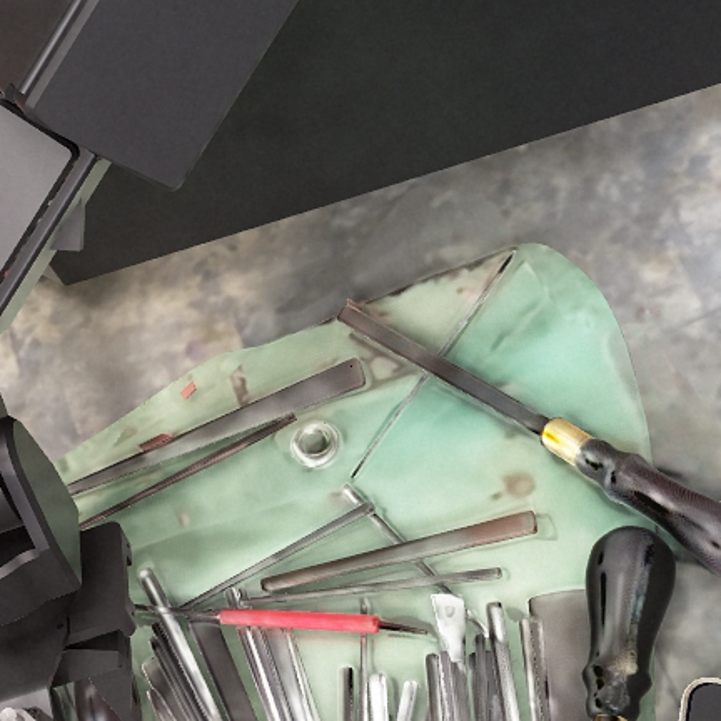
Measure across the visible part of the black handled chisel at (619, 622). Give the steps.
True span ≈ 3.4 cm
Edges: (589, 622), (662, 624)
Span in pixels = √((662 - 589)² + (624 - 622)²) = 73 px
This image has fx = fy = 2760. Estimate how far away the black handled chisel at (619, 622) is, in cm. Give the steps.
Distance from the camera = focal length × true span / span in pixels = 2760 × 3.4 / 73 = 128.5 cm
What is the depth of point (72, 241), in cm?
119.5
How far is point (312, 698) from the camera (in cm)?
135.5
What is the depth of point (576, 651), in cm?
131.7
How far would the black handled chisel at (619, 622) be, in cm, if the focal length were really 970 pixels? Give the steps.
Distance from the camera = focal length × true span / span in pixels = 970 × 3.4 / 73 = 45.2 cm
